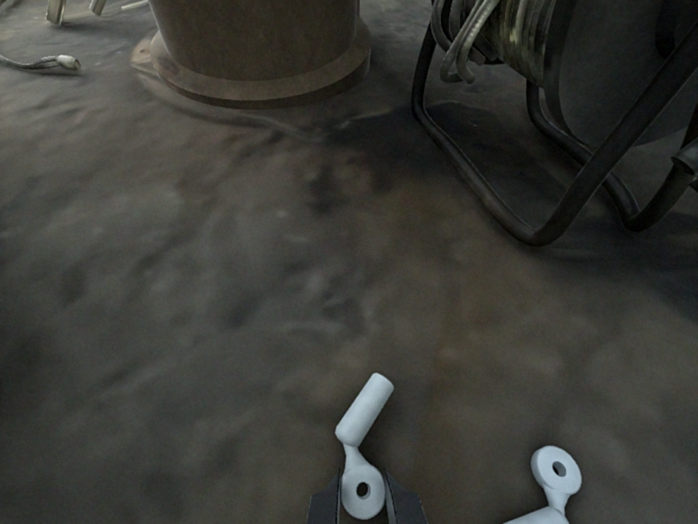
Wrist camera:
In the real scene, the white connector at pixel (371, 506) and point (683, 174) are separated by 31.6 cm, point to point.
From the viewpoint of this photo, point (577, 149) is 37.6 cm away.
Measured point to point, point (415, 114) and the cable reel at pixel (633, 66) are 21.4 cm apart.
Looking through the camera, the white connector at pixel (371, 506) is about 16.0 cm away.
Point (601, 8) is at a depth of 18.7 cm.
